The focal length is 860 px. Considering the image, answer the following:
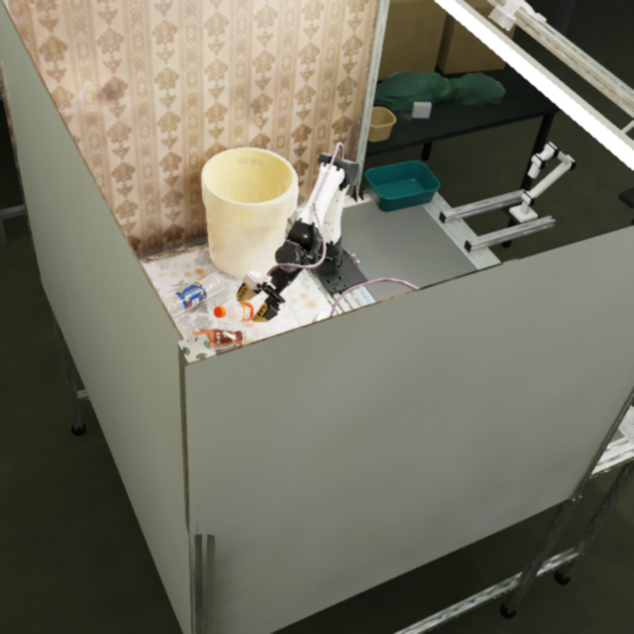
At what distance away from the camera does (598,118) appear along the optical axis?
173.2cm

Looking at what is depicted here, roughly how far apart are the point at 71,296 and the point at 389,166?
4.356 feet

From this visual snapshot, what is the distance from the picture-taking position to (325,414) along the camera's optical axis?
1.37m

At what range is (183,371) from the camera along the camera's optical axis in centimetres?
117.0

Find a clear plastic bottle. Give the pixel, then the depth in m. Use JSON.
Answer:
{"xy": [235, 308], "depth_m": 2.165}

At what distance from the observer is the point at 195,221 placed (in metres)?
2.67

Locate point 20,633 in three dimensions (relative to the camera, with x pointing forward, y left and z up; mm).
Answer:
(2567, 890, -949)

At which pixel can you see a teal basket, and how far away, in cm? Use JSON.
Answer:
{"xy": [399, 191], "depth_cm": 294.0}

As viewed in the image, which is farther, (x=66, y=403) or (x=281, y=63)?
(x=66, y=403)

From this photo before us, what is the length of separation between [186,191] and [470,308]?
4.663ft

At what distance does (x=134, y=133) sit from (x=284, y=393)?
1.32 m

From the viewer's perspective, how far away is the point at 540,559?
246.5 centimetres

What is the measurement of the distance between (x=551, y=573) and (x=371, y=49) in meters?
1.79

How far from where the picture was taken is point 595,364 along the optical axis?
1.71 meters

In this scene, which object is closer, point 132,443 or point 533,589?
point 132,443

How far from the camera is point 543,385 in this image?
167.3 centimetres

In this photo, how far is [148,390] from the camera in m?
1.46

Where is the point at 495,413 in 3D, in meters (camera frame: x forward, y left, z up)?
(1.661, -0.347, -0.188)

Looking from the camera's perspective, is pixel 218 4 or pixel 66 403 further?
pixel 66 403
